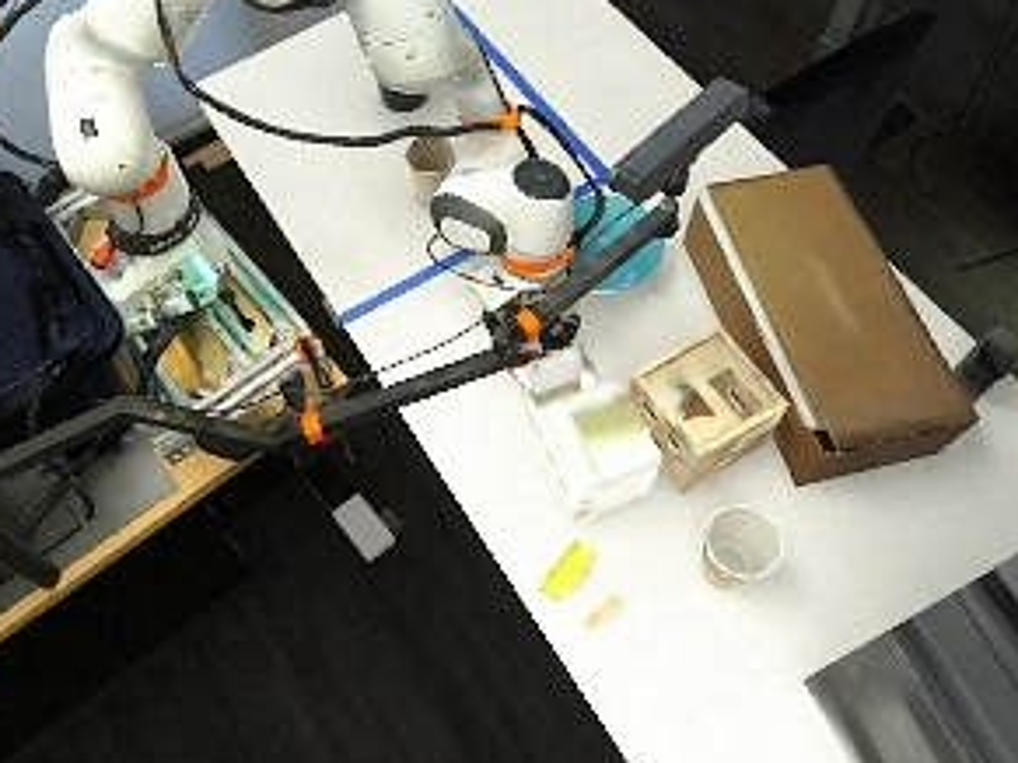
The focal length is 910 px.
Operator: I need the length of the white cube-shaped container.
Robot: 228 mm
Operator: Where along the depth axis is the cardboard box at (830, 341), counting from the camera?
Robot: 1181 mm
